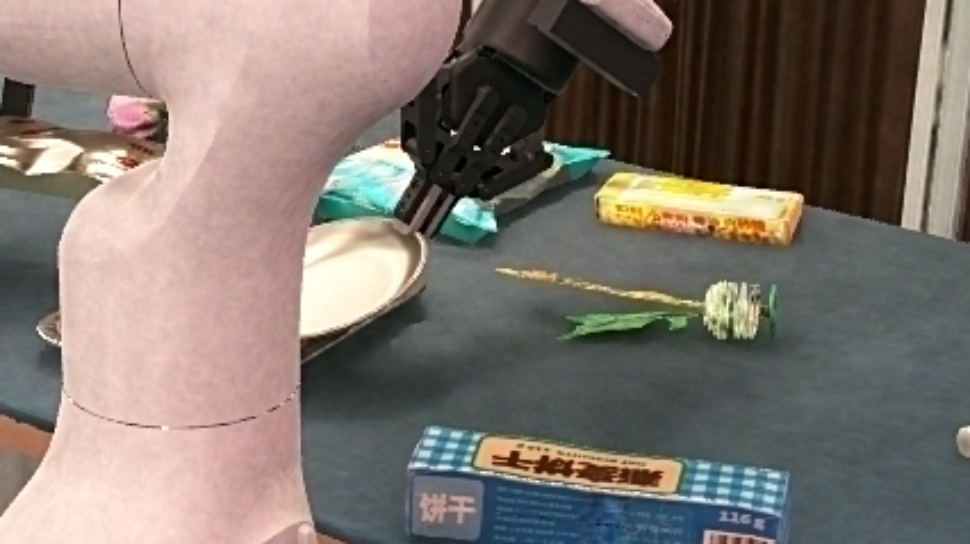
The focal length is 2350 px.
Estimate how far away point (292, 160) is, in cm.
100.1
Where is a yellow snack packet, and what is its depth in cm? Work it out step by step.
Position in the image: (645, 196)
Endpoints: (594, 195), (798, 220)
Size in pixels = sqrt((798 - 594)^2 + (220 - 195)^2) = 206 px
Actual size: about 15.6 cm
Distance from the camera = focal length * actual size / size in pixels = 2350 * 15.6 / 206 = 178.0 cm
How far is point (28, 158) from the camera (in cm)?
162.3
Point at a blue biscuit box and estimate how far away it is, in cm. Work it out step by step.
Position in the image: (622, 504)
Endpoints: (405, 480), (789, 525)
Size in pixels = sqrt((789 - 405)^2 + (525 - 480)^2) = 387 px
Actual size: about 20.8 cm
Distance from the camera = focal length * actual size / size in pixels = 2350 * 20.8 / 387 = 126.3 cm
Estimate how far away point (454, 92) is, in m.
1.479
